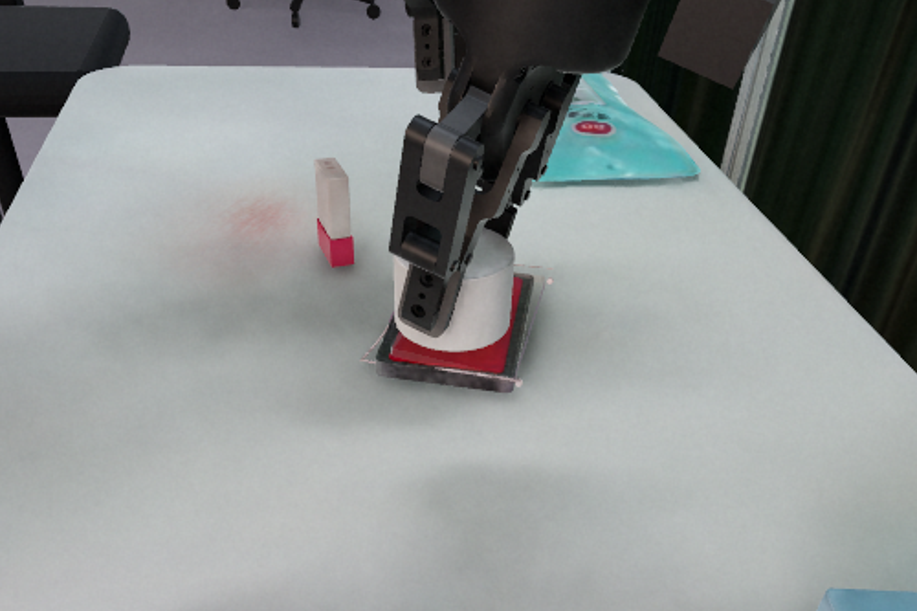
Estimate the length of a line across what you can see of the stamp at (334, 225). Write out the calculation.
Physical size ~ 7.2 cm
Edge pixels: (331, 158), (337, 265)
Apparent size = sqrt((337 - 331)**2 + (265 - 158)**2) = 107 px
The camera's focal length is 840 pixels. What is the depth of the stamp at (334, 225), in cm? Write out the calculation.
Depth = focal length * physical size / apparent size = 840 * 7.2 / 107 = 56.5 cm
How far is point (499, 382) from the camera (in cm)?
48.7
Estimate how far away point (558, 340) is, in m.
0.54
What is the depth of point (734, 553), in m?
0.41
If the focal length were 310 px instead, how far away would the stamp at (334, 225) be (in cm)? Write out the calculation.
Depth = focal length * physical size / apparent size = 310 * 7.2 / 107 = 20.9 cm
